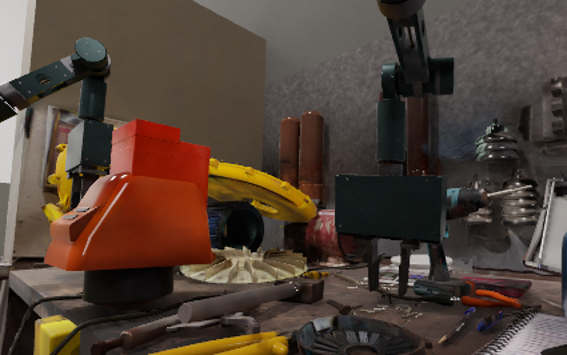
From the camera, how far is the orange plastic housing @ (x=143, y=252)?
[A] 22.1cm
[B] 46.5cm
B
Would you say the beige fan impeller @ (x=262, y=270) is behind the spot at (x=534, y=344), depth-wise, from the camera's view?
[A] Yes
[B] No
A
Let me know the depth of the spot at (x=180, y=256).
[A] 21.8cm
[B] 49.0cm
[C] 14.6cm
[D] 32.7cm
B
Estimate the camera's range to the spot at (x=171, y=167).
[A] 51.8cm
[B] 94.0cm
A
